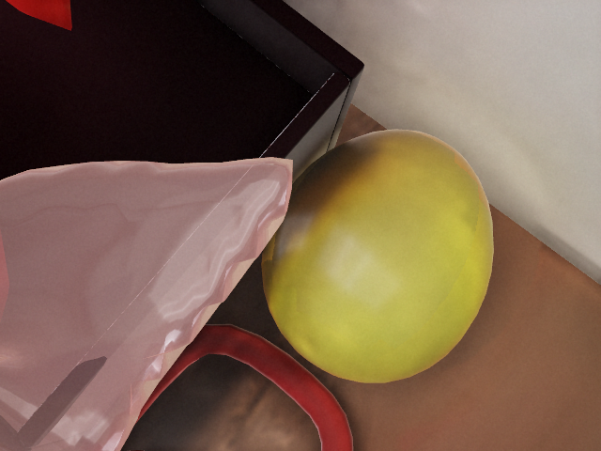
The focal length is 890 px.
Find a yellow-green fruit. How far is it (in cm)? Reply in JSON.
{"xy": [399, 259], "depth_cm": 20.8}
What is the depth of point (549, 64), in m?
0.189
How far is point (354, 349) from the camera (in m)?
0.215
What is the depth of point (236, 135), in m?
0.222
